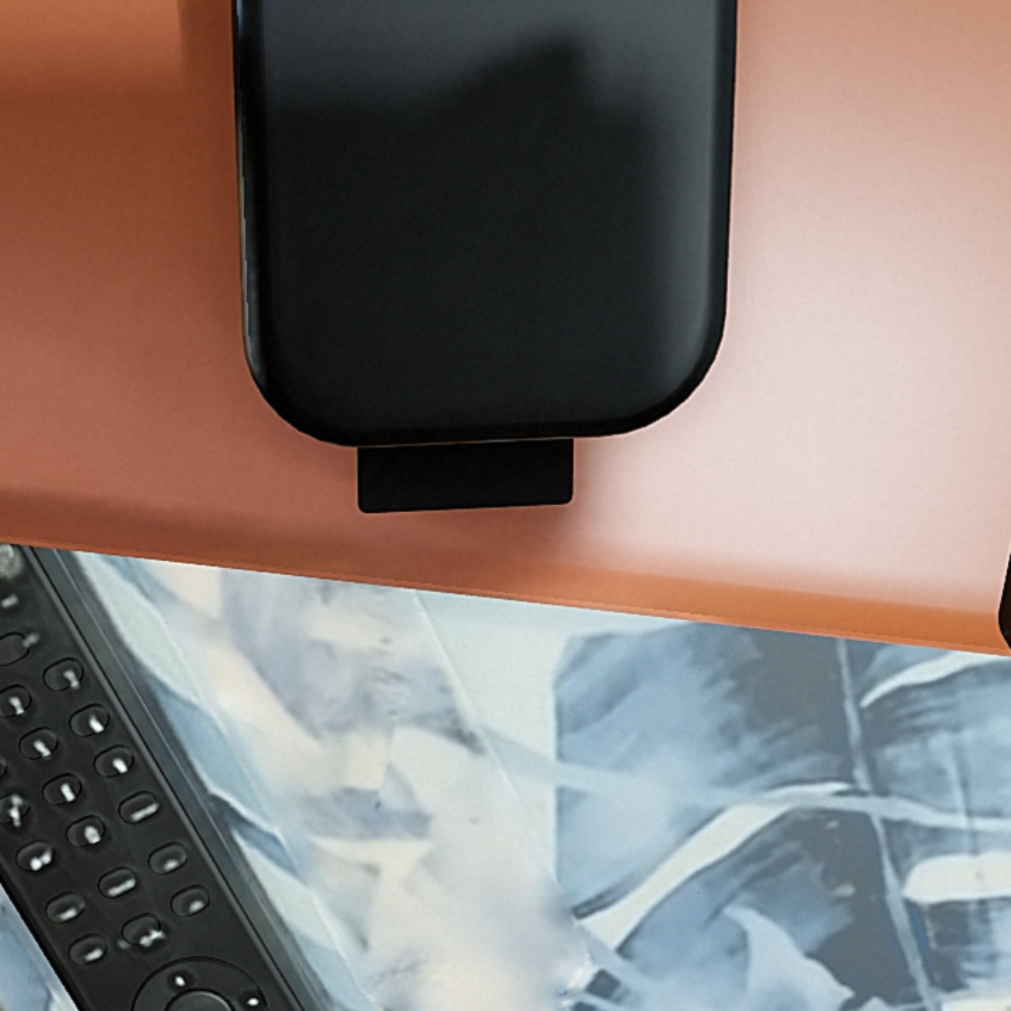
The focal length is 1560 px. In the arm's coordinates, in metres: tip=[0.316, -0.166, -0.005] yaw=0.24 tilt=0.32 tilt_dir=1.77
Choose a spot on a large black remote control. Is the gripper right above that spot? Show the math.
Large black remote control: pixel (23, 668)
Spot straight below the gripper: (344, 308)
Offset right in the image ≈ -0.059 m
Offset up in the image ≈ -0.080 m
Image right, in the arm's axes = (cos(yaw), sin(yaw)) = (cos(0.24), sin(0.24)) = (0.971, 0.238)
Image up, in the arm's axes = (-sin(yaw), cos(yaw)) = (-0.238, 0.971)
Move = offset right * image right + offset up * image up = -0.059 * (0.971, 0.238) + (-0.080) * (-0.238, 0.971) = (-0.038, -0.092) m
New position = tip + move = (0.316, -0.166) + (-0.038, -0.092) = (0.278, -0.258) m
Distance to move = sqrt((-0.038)^2 + (-0.092)^2) = 0.100 m
Lined up (within 0.02 m)? 0.100 >= 0.02, so no
